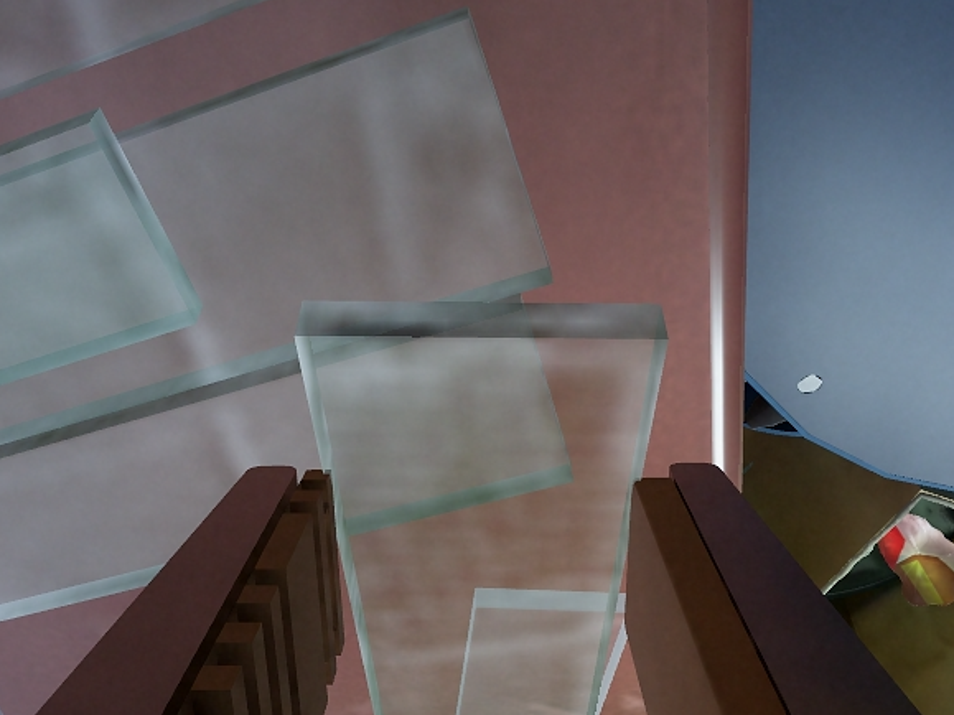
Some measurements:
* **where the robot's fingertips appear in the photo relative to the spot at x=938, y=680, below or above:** Above.
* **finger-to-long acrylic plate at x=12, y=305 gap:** 6.2 cm.
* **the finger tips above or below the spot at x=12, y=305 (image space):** Below.
